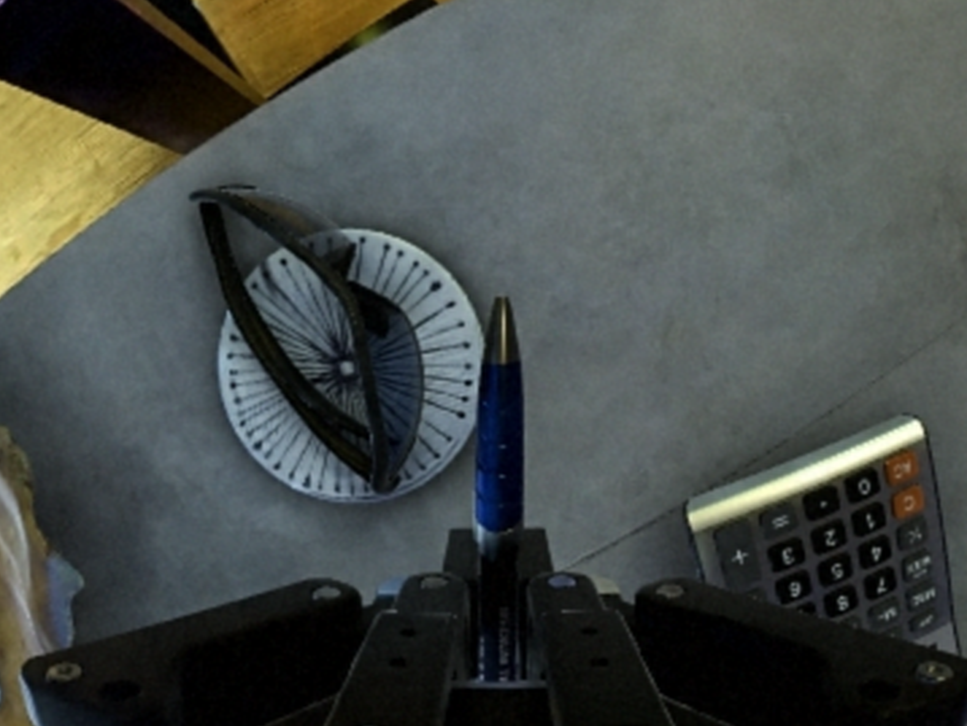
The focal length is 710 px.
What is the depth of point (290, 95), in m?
0.262
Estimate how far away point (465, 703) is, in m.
0.081
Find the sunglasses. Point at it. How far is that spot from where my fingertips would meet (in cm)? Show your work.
Where the fingertips would meet: at (497, 568), depth ≈ 16.2 cm
Sunglasses: at (368, 309), depth ≈ 23.1 cm
Forward = object depth - fingertip depth = 23.1 - 16.2 = 6.9 cm
Right of the fingertips ≈ -4.3 cm
Down from the fingertips ≈ -6.4 cm
Straight-line distance = √(forward² + right² + down²) = √(6.9² + (-4.3)² + (-6.4)²) = 10.3 cm
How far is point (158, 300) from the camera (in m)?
0.266
